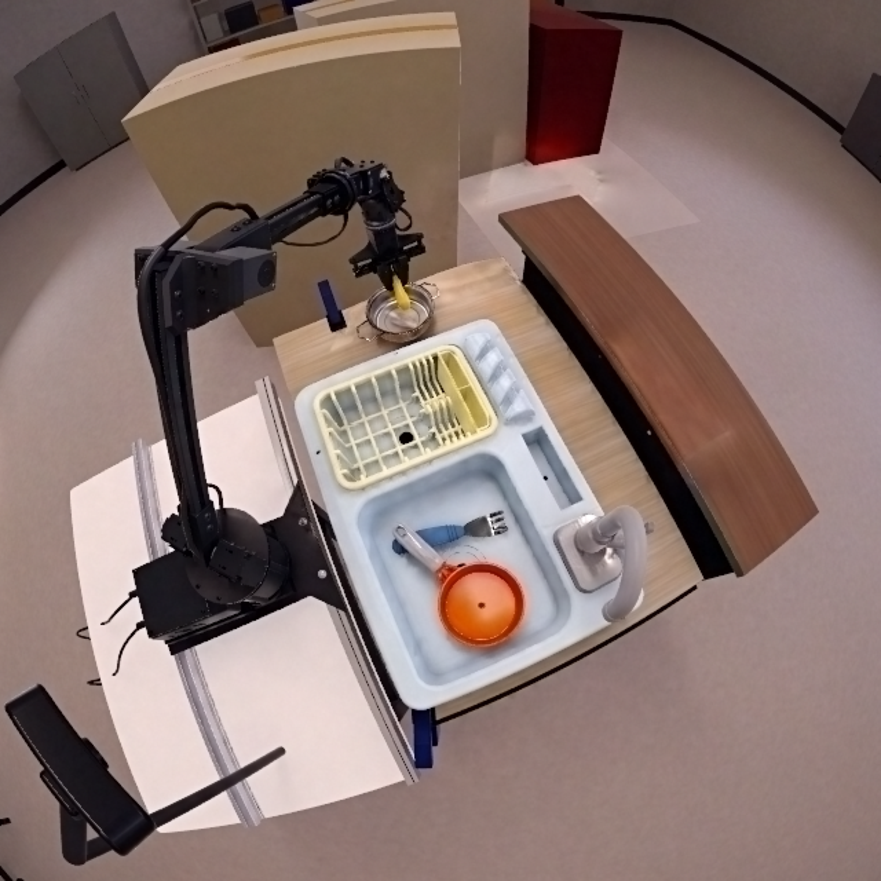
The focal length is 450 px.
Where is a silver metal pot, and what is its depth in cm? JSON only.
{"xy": [383, 315], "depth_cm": 67.1}
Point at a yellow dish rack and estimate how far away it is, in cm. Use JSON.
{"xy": [461, 380], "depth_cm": 53.3}
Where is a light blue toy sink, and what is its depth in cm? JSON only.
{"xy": [540, 549], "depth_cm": 46.5}
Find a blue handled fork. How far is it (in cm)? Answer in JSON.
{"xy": [482, 529], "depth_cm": 51.1}
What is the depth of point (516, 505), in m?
0.489
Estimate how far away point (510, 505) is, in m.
0.518
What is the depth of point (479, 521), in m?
0.515
